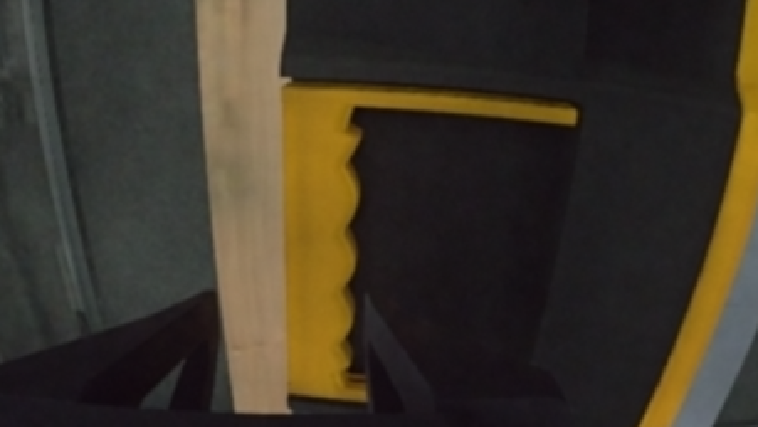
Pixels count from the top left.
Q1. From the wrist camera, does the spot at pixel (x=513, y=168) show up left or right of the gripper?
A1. Right

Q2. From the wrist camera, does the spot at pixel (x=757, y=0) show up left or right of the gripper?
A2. Right

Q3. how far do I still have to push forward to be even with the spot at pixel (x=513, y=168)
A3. About 1.3 inches

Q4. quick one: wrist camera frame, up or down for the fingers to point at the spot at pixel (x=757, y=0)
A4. Up

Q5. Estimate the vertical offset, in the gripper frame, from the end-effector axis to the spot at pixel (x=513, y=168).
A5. Up 1.2 inches

